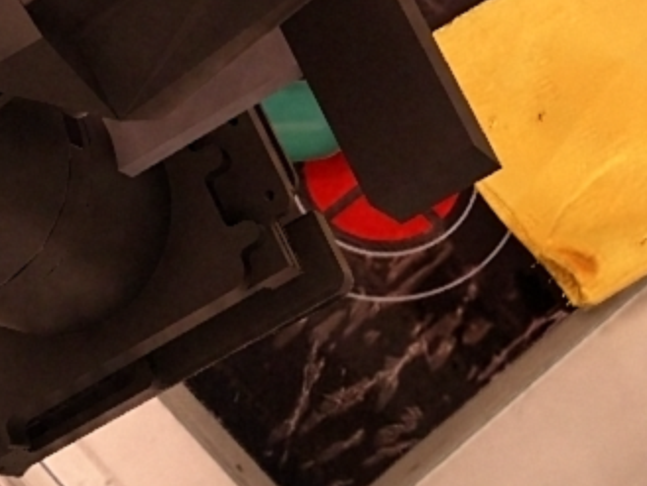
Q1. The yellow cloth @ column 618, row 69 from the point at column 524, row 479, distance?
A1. approx 140 mm

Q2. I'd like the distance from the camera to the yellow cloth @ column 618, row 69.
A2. It's roughly 729 mm from the lens.

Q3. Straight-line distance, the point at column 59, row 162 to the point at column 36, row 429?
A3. Approximately 102 mm.

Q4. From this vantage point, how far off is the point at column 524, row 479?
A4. I'd estimate 683 mm.

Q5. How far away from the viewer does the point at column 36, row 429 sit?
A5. It's about 534 mm away.

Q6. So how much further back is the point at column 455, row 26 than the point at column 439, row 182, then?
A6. 261 mm farther.

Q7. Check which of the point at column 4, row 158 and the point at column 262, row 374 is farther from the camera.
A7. It would be the point at column 262, row 374.

